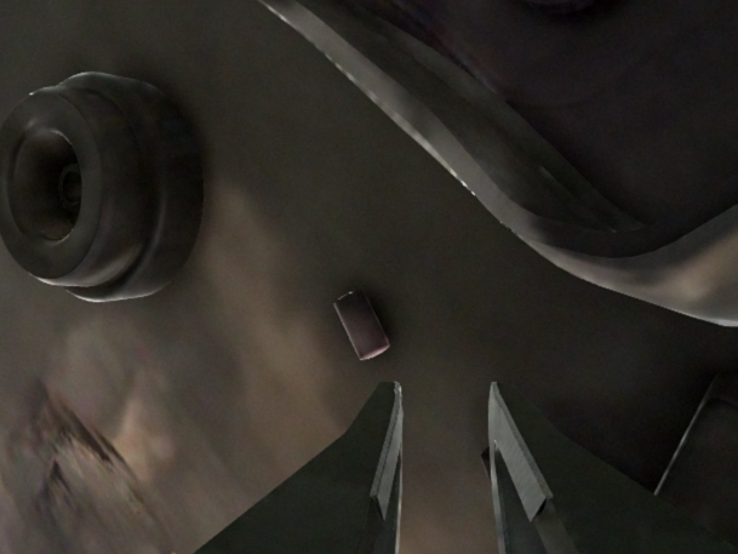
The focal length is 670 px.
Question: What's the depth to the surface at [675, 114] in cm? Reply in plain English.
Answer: Looks like 20.5 centimeters.

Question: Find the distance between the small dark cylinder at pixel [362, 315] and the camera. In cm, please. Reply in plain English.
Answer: Roughly 27.3 centimeters from the viewpoint.

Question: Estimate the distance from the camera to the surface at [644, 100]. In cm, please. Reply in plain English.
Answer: 21.0 centimeters from the camera.

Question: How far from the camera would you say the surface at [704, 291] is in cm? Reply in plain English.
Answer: Looks like 14.6 centimeters.

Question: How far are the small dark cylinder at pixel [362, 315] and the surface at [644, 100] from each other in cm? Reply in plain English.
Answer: I get 13.3 centimeters.

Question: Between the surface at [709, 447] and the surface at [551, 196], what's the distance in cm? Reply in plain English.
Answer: My estimate is 8.5 centimeters.

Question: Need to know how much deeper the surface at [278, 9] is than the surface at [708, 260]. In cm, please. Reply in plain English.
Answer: It's 5.5 centimeters farther away.

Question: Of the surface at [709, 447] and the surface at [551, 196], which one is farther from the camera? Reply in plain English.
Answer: The surface at [551, 196], I'd say.

